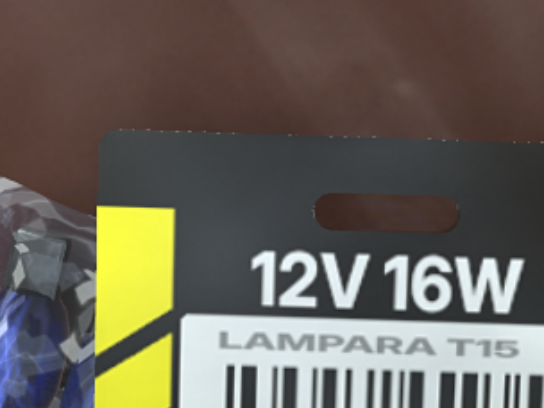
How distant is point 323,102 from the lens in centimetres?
12.2

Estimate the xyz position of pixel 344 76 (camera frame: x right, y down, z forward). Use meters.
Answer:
(0.013, -0.022, 0.121)

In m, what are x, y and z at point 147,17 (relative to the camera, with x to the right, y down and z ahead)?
(-0.021, -0.032, 0.124)

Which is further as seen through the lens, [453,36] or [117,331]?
[453,36]

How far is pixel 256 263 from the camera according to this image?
0.235 ft

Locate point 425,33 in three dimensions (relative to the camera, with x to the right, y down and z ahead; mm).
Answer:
(26, -29, 119)

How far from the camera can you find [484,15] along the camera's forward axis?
0.387 feet

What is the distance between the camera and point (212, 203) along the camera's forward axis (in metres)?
0.072

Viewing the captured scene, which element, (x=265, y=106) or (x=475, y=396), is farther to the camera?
(x=265, y=106)

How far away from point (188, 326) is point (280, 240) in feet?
0.042

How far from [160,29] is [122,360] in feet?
0.224

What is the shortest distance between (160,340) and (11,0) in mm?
79

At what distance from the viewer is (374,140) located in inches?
2.75

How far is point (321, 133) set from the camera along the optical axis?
0.122 m

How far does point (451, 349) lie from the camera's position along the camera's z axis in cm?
7.0

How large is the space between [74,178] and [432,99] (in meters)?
0.064

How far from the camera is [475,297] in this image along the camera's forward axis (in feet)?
0.229

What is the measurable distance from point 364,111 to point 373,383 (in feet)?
0.200

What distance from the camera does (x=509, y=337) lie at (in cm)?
7.0

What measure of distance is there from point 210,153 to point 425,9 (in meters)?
0.064
